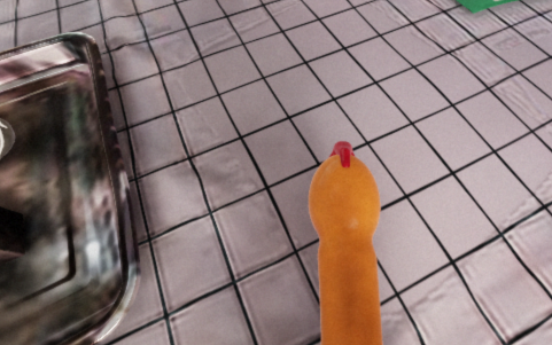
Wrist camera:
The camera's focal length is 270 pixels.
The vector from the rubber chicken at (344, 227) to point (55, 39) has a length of 28.9 cm.
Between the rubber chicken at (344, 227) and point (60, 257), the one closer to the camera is the rubber chicken at (344, 227).
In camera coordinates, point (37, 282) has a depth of 18.3 cm.
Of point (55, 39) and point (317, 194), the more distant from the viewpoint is point (55, 39).
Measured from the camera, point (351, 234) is 11.1 cm away.
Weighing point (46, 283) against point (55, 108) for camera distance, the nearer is point (46, 283).
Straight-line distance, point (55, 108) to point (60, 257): 12.8 cm.
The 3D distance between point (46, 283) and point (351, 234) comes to 17.9 cm.
